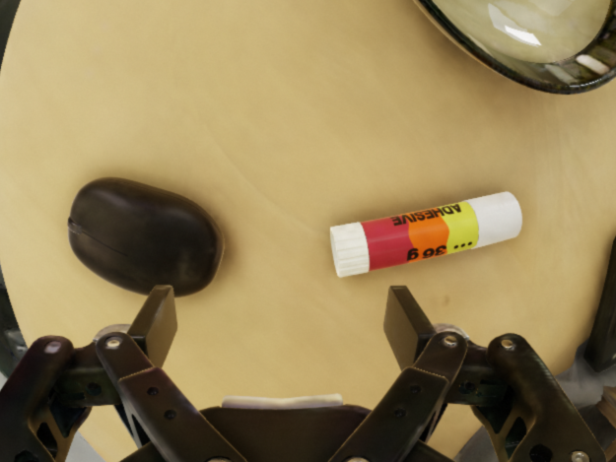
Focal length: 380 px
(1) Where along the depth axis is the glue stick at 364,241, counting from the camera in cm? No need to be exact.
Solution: 20 cm.
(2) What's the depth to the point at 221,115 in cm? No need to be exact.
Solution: 19 cm.
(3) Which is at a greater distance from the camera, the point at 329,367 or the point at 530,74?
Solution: The point at 329,367.
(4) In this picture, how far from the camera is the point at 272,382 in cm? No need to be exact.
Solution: 26 cm.
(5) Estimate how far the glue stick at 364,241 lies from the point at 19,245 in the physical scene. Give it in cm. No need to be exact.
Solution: 23 cm.
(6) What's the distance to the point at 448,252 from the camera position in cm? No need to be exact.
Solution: 21 cm.
